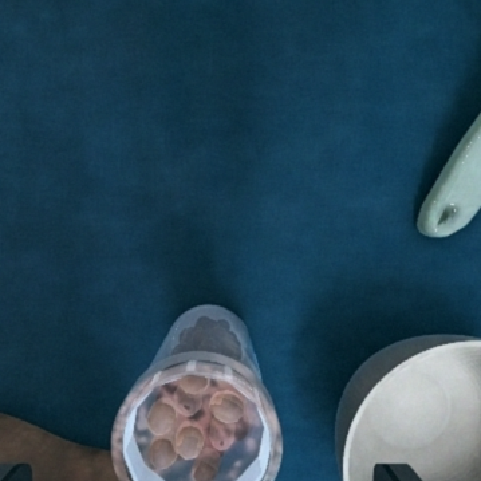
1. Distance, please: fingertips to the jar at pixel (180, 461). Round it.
3 cm.
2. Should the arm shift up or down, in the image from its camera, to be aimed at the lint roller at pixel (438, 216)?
Up.
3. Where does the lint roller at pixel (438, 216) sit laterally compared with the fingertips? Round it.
Right 13 cm.
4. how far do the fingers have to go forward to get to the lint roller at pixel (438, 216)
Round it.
11 cm.
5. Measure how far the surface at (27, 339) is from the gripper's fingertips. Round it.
17 cm.
